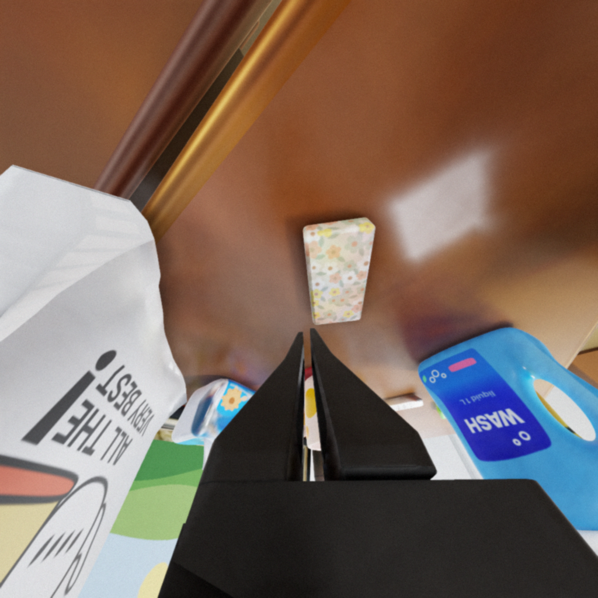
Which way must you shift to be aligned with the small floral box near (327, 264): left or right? Right.
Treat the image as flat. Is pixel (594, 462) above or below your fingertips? Below.
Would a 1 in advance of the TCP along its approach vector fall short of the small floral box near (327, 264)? Yes.
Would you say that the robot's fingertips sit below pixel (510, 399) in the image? No.
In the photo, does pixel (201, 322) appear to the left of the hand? Yes.
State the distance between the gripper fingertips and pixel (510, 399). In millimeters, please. 281 mm.
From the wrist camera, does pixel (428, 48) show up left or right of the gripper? Right.
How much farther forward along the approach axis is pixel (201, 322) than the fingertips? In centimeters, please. 8.6 cm.
